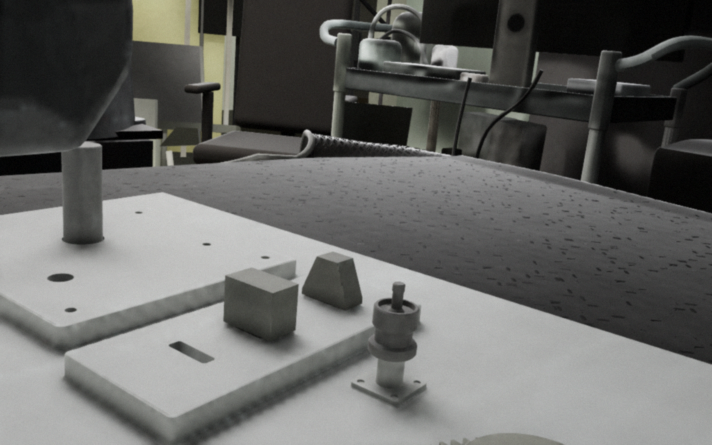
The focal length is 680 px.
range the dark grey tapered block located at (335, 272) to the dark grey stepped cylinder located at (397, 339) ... 51mm
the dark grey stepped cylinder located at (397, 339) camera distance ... 199mm
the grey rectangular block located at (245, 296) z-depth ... 216mm
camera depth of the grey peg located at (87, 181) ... 286mm
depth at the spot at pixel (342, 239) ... 380mm
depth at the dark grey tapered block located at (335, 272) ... 243mm
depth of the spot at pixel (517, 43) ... 1293mm
